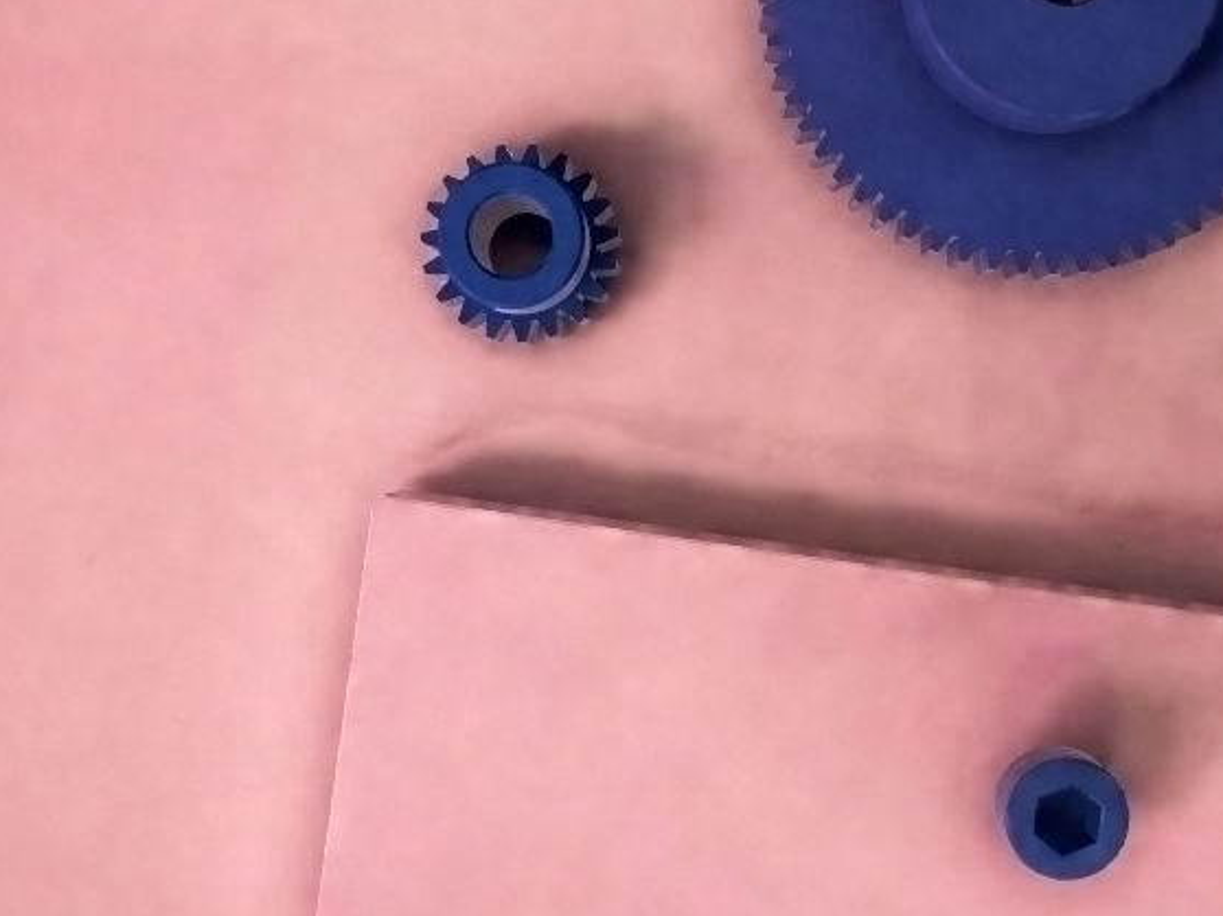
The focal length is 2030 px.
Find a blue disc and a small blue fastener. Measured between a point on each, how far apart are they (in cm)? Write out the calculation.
Blue disc: at (908, 25), depth: about 21.2 cm
Small blue fastener: at (1064, 816), depth: about 20.5 cm
Offset in the image plane: about 8.3 cm
Depth offset = 21.2 - 20.5 = 0.7 cm
Total distance = sqrt(offset in the image plane^2 + depth offset^2) = sqrt(8.3^2 + 0.7^2) = 8.3 cm
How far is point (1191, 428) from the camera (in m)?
0.225
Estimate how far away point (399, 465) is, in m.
0.226
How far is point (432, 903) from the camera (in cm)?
21.3
